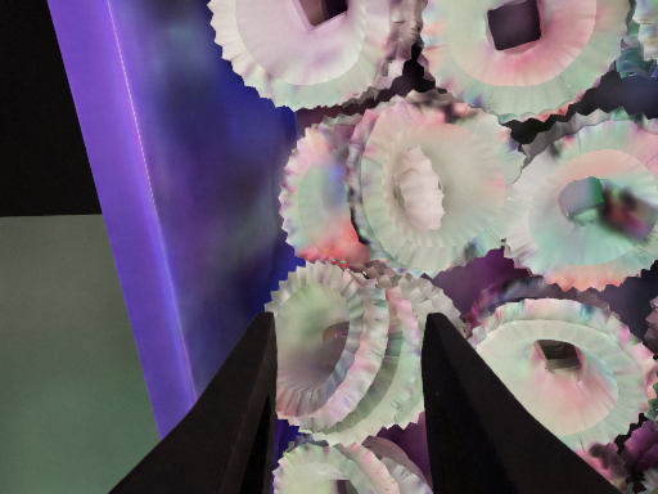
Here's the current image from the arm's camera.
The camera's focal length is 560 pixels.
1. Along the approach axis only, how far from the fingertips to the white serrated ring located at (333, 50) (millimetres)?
122 mm.
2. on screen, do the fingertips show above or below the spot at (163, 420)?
Above.
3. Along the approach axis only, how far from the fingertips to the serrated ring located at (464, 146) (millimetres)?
101 mm.
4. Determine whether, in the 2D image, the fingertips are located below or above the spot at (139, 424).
Above.
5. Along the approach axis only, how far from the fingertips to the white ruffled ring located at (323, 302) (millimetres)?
77 mm.
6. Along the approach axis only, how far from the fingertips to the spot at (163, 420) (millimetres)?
42 mm.
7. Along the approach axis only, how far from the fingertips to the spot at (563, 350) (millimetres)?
83 mm.
